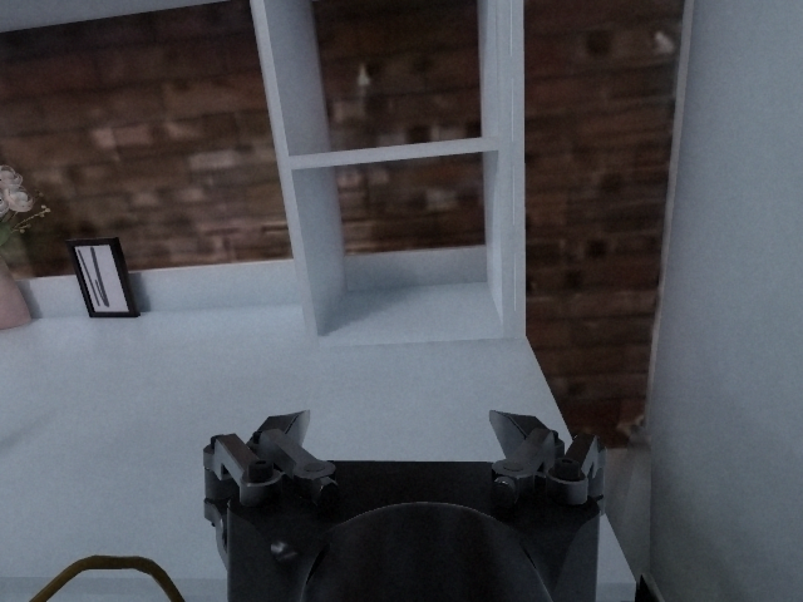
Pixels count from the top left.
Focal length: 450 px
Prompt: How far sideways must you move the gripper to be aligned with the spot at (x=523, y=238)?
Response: Estimate: 0.165m to the right.

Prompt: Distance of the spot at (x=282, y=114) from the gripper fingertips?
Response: The fingertips are 0.447m from the spot at (x=282, y=114).

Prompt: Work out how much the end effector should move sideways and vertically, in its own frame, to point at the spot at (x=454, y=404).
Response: It's 0.064m to the right and 0.062m down in the gripper's frame.

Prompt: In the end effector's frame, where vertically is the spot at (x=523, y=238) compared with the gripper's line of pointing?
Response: Moving 0.117m up aligns it.

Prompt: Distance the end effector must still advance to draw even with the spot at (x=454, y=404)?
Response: Approximately 0.230m.

